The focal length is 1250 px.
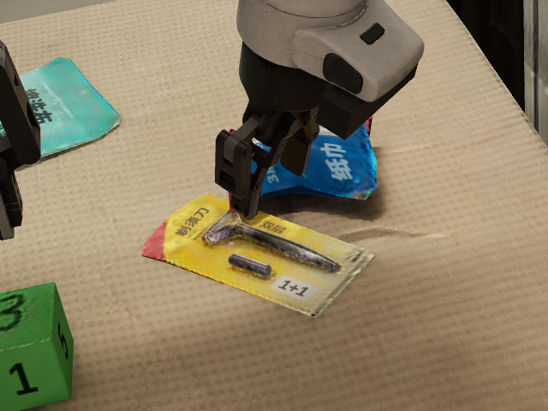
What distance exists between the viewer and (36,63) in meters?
1.391

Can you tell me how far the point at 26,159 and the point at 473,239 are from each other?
1.724ft

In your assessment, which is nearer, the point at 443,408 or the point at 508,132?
the point at 443,408

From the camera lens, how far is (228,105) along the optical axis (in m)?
1.268

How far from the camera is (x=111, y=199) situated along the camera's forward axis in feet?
3.825

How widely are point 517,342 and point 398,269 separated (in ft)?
0.424

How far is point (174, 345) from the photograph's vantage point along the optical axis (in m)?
0.995

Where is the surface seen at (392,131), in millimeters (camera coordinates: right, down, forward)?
(113, -71, 1192)

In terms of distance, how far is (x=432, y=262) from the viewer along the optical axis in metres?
1.033

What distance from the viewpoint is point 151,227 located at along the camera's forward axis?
1.123 metres

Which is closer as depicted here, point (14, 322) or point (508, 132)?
point (14, 322)

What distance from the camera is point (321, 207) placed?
1112 millimetres

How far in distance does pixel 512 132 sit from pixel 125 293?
0.392 metres

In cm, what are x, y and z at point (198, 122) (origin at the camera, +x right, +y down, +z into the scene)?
(-7.6, -8.3, 125.0)

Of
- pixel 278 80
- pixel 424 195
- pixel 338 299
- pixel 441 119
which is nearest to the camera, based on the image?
pixel 278 80

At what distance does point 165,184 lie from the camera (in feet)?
3.848

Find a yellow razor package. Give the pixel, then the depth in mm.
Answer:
(300,275), 1040 mm

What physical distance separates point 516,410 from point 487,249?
0.595ft
